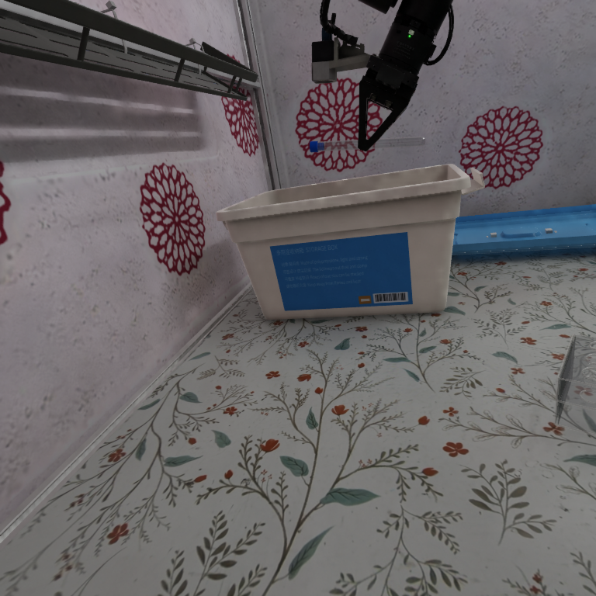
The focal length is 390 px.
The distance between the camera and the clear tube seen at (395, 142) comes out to 542 mm.
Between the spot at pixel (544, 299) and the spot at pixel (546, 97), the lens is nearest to the spot at pixel (544, 299).
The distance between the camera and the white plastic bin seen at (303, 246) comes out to 530 mm.
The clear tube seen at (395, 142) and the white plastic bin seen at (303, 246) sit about 192 mm from each other.
